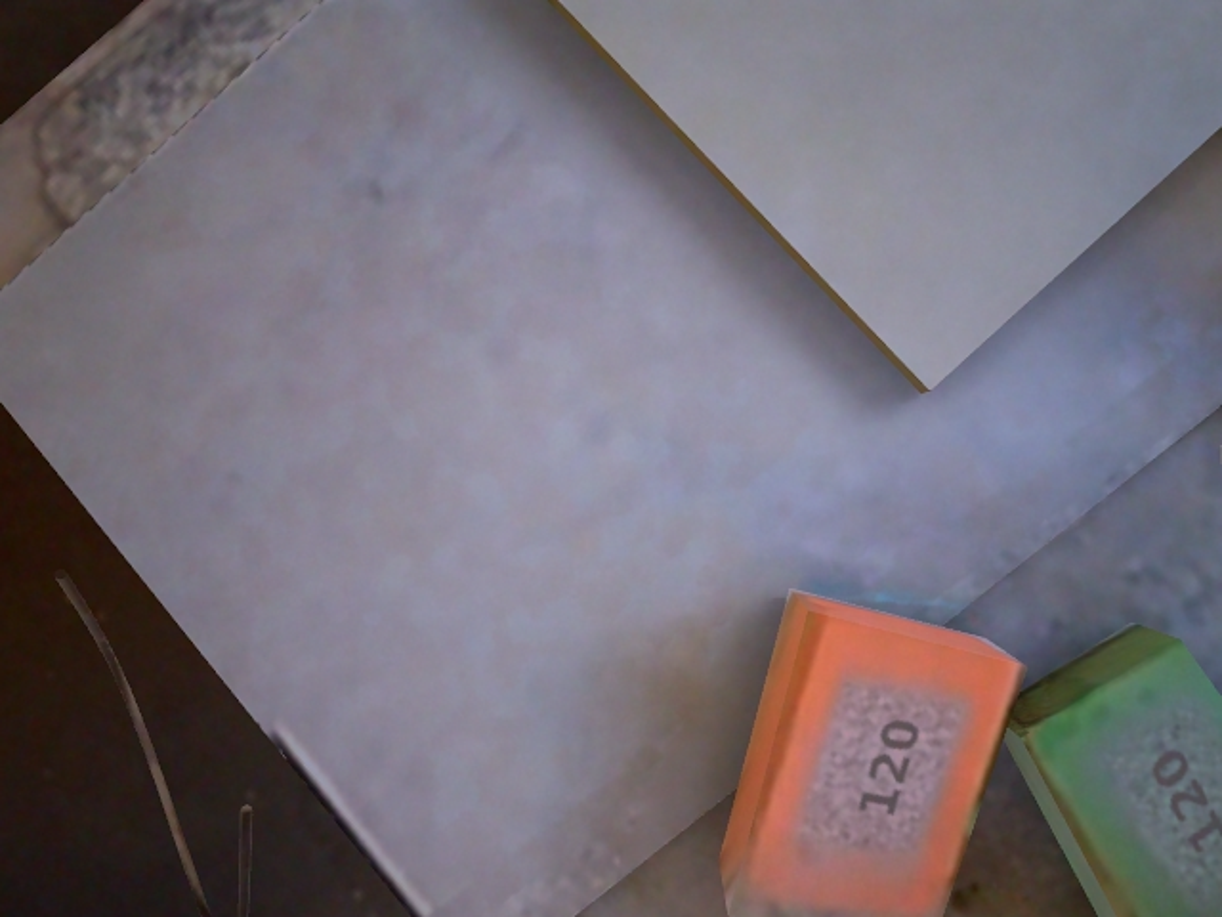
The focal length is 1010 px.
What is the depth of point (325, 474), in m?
0.342
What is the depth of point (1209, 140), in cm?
31.9
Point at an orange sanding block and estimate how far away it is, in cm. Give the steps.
Pixel: (873, 795)
Edges: (748, 748), (979, 808)
Size in the image = √((979 − 748)² + (808 − 748)²) = 239 px
Physical size ≈ 6.9 cm
Distance from the camera = focal length × physical size ÷ size in the image = 1010 × 6.9 ÷ 239 = 29.2 cm
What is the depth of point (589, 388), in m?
0.335
